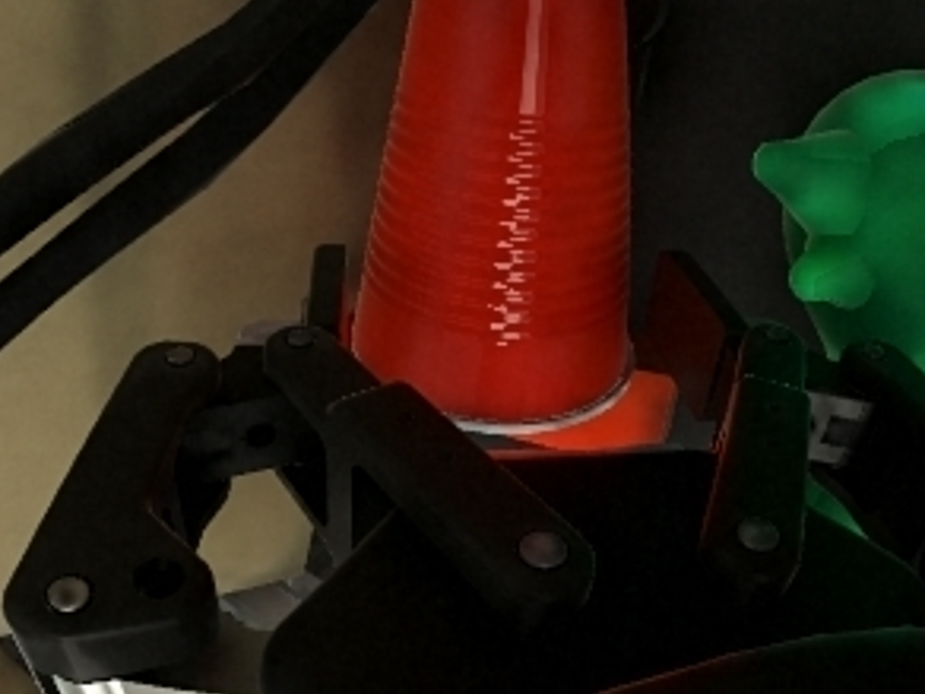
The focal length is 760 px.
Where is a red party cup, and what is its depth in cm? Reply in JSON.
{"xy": [546, 106], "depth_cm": 14.2}
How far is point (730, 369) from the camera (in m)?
0.13
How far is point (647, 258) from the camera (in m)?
0.21
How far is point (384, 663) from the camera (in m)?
0.07
